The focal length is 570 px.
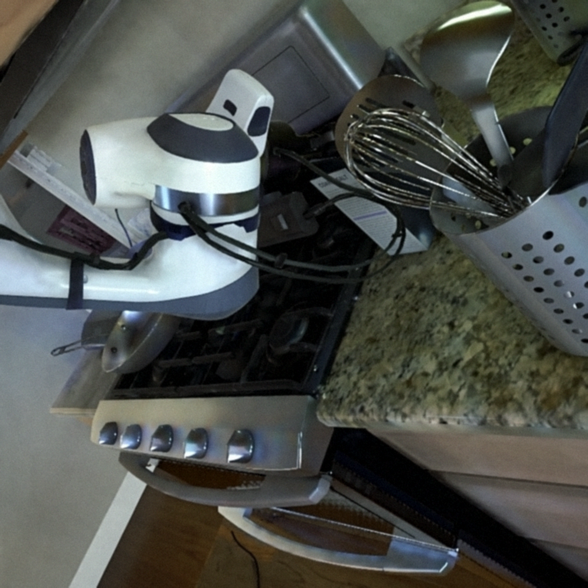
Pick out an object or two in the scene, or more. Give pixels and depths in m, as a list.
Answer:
- stove knob [107,437]: 1.161 m
- dark spatula [560,133]: 0.317 m
- steel serving spoon [469,59]: 0.466 m
- metal whisk [494,177]: 0.455 m
- gas stove [285,384]: 0.772 m
- steel frying pan [148,328]: 1.308 m

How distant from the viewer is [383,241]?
2.560 feet

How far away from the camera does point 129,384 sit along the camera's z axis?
51.43 inches

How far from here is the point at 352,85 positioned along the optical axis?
88.1cm

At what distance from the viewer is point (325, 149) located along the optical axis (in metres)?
0.640

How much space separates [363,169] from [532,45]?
51.1 cm

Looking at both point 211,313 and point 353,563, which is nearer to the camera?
point 211,313

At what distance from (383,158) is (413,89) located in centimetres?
6.5

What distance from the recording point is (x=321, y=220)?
109.5 cm

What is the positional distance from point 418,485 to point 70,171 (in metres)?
1.453

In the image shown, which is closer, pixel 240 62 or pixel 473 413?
pixel 473 413

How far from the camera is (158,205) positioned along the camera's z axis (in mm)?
490

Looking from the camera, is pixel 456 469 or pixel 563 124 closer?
pixel 563 124

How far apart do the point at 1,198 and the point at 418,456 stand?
0.569m

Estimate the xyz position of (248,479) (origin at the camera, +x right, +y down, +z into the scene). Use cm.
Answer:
(-7.9, 32.2, 99.2)

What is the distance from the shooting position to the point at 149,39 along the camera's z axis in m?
1.193

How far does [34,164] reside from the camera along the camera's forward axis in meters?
1.819

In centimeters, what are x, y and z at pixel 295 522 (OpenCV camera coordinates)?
(0.4, 50.8, 127.2)
